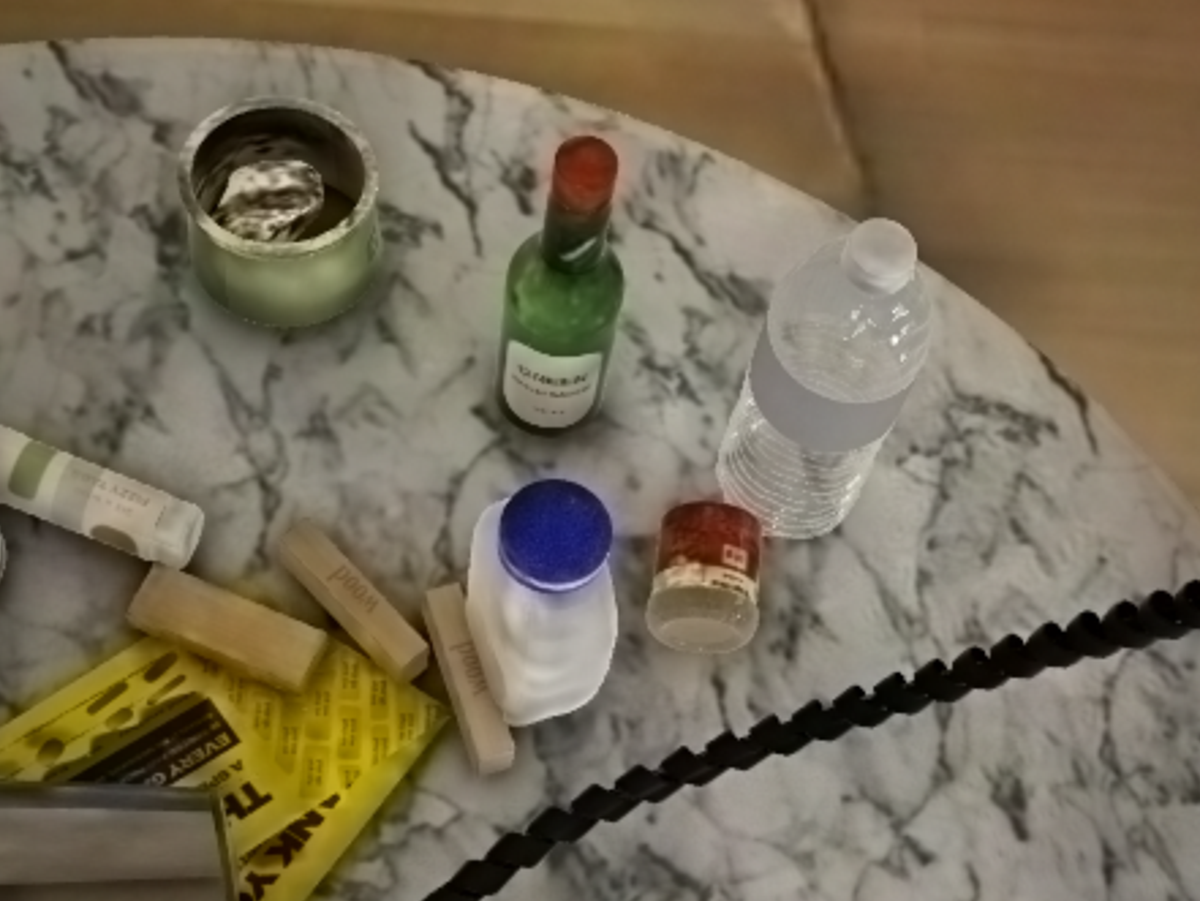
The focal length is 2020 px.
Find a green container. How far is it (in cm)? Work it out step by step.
Pixel: (248, 208)
Opposite edges: (272, 95), (287, 326)
Size in pixels = √((287 − 272)² + (326 − 95)²) = 231 px
Physical size ≈ 9.8 cm
Depth = focal length × physical size ÷ size in pixels = 2020 × 9.8 ÷ 231 = 85.7 cm
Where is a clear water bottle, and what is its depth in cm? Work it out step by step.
Pixel: (836, 385)
Opposite edges: (751, 361), (894, 424)
Size in pixels = √((894 − 751)² + (424 − 361)²) = 156 px
Physical size ≈ 6.2 cm
Depth = focal length × physical size ÷ size in pixels = 2020 × 6.2 ÷ 156 = 80.3 cm
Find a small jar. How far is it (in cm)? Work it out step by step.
Pixel: (727, 559)
Opposite edges: (700, 652), (706, 520)
Size in pixels = √((706 − 700)² + (652 − 520)²) = 132 px
Physical size ≈ 5.9 cm
Depth = focal length × physical size ÷ size in pixels = 2020 × 5.9 ÷ 132 = 90.3 cm
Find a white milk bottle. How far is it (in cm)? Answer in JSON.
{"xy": [534, 627], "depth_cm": 74.2}
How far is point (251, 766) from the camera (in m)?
0.806
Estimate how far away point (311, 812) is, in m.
0.801
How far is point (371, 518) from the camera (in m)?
0.862
